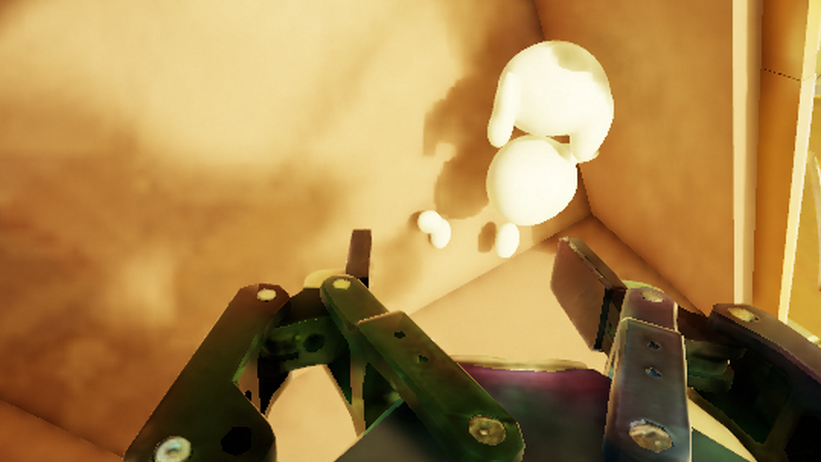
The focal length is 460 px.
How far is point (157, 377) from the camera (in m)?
0.317
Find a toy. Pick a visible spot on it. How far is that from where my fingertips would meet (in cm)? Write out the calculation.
Where the fingertips would meet: at (460, 251), depth ≈ 17.3 cm
Toy: at (535, 77), depth ≈ 18.1 cm
Forward = object depth - fingertip depth = 18.1 - 17.3 = 0.8 cm
Right of the fingertips ≈ 3.1 cm
Down from the fingertips ≈ -6.8 cm
Straight-line distance = √(forward² + right² + down²) = √(0.8² + 3.1² + (-6.8)²) = 7.5 cm
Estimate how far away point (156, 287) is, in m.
0.275
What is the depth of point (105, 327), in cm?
28.3
